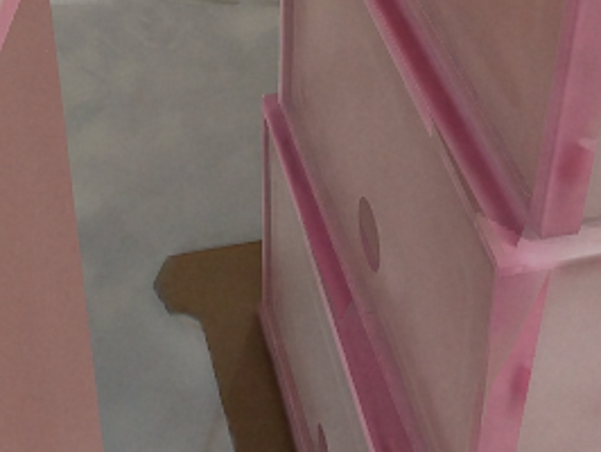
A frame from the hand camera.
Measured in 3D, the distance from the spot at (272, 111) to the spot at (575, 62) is 26 cm.
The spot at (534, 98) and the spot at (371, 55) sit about 10 cm from each other.
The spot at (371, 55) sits 39 cm from the camera.
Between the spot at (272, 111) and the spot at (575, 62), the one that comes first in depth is the spot at (575, 62).
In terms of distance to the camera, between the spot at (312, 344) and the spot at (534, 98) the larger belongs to the spot at (312, 344).
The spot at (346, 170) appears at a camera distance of 45 cm.
